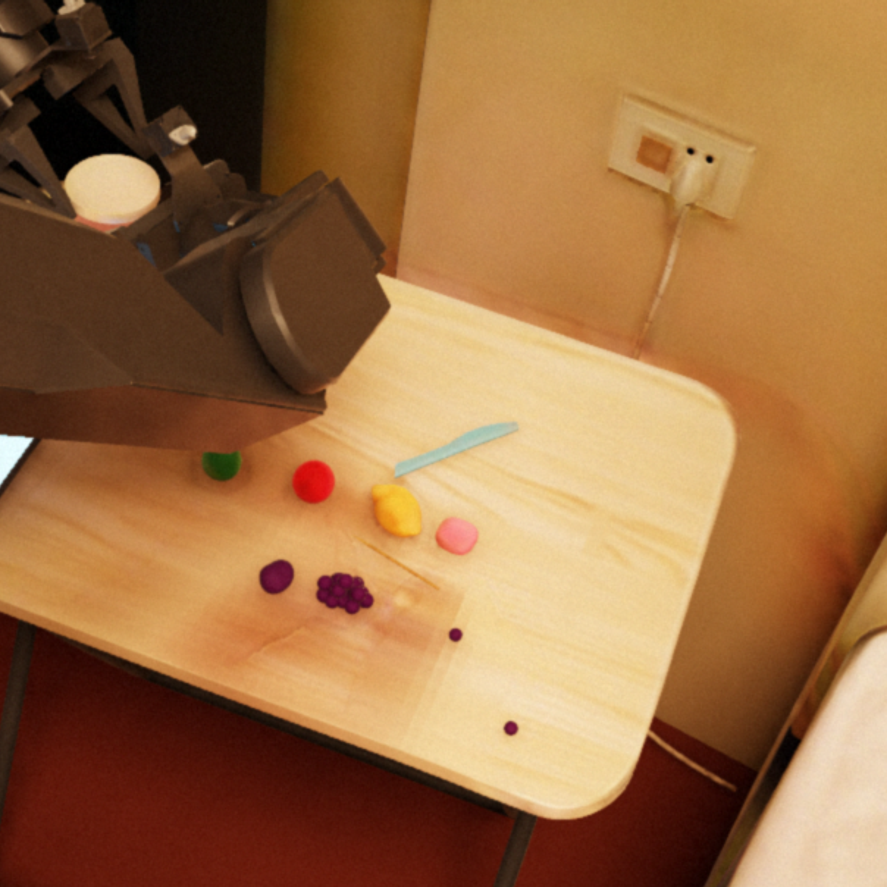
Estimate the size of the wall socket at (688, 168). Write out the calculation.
True span ≈ 11.9 cm
Endpoints: (612, 136), (744, 192)
Span in the image = √((744 - 612)² + (192 - 136)²) = 143 px
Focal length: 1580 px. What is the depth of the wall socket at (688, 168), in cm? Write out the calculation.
Depth = focal length × true span / span in the image = 1580 × 11.9 / 143 = 131.5 cm
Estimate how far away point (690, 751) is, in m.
1.790
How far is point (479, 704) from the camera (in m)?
1.005
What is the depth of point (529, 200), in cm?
141.2
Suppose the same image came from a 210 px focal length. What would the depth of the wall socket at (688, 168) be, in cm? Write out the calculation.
Depth = focal length × true span / span in the image = 210 × 11.9 / 143 = 17.5 cm
